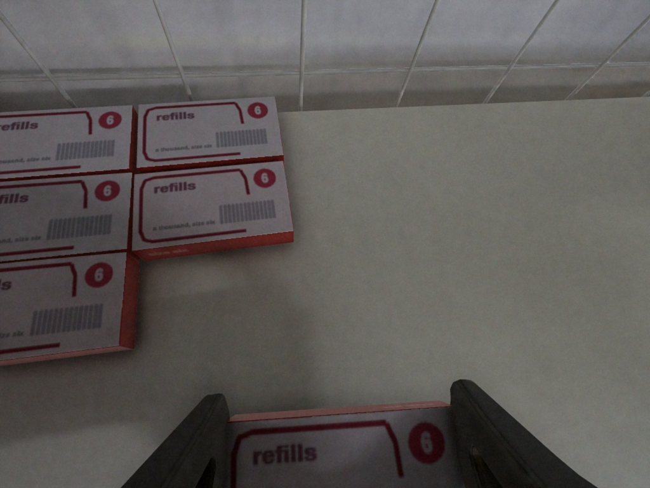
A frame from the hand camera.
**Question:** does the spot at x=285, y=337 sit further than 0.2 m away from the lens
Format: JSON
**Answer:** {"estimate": false}

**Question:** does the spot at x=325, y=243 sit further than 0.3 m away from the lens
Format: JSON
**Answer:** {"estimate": false}

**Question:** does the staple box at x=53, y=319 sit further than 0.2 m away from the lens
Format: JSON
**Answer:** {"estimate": false}

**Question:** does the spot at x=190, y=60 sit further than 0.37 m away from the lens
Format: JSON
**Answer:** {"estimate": false}

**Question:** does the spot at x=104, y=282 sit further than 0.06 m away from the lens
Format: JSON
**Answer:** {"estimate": true}

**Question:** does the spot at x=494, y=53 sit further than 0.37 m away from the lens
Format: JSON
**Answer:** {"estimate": false}

